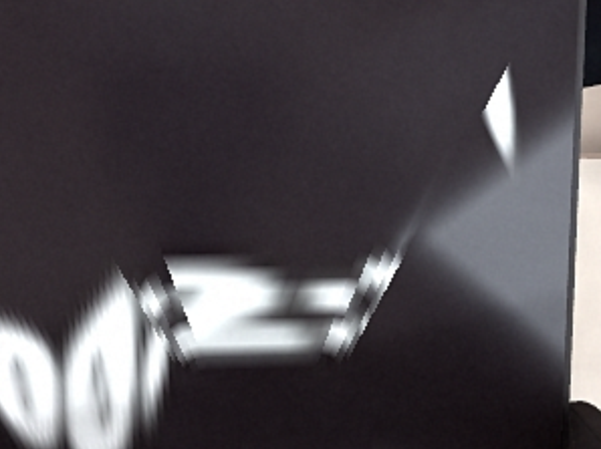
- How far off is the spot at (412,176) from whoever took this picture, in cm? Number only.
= 10.3
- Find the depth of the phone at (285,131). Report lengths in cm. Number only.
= 10.1
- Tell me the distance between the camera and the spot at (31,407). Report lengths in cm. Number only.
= 10.2
